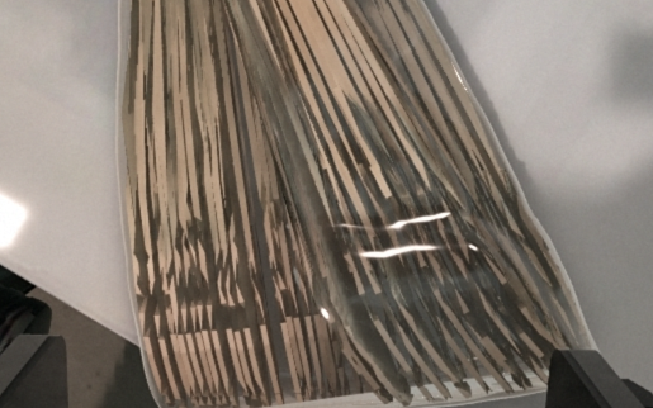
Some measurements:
### Measure how far the spot at pixel column 29, row 226 and the spot at pixel column 514, row 156 are from each other. [cm] A rough figure will do. Tell me briefly.
Straight line: 19 centimetres.

### Pick the farther one: the spot at pixel column 514, row 156 or the spot at pixel column 595, row 401. Tell me briefly.
My answer is the spot at pixel column 514, row 156.

### Quick one: depth of the spot at pixel column 116, row 37 in cm? A rough figure will do. Tell me briefly.
That's 32 centimetres.

### please estimate depth for the spot at pixel column 618, row 256
[cm] A rough figure will do. Tell me briefly.
The camera is 33 centimetres from the spot at pixel column 618, row 256.

### In this picture, how far from the camera is the spot at pixel column 559, row 18 in cm? A rough figure will do. Tell me briefly.
It's roughly 32 centimetres from the lens.

### What distance is the spot at pixel column 48, row 213 from the camera at in cm? A rough figure will do. Tell me briefly.
Approximately 32 centimetres.

